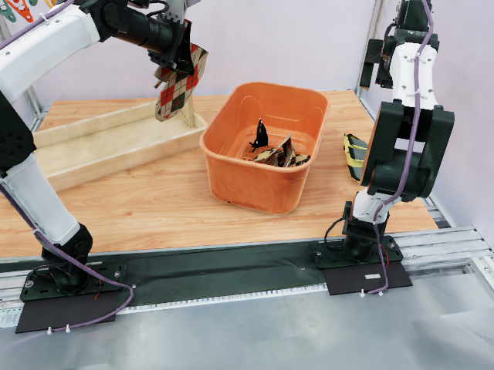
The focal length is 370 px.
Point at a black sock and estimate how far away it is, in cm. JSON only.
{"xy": [263, 138], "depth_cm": 109.5}
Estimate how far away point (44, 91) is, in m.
1.312
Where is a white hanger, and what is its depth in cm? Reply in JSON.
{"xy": [21, 12], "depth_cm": 78.3}
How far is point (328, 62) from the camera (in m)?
1.380
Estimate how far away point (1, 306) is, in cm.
73.6
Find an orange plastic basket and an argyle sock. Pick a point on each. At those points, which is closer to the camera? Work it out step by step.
Orange plastic basket: at (256, 193), depth ≈ 88.5 cm
Argyle sock: at (288, 150), depth ≈ 100.6 cm
Comparison: 88.5 < 100.6
Closer: orange plastic basket
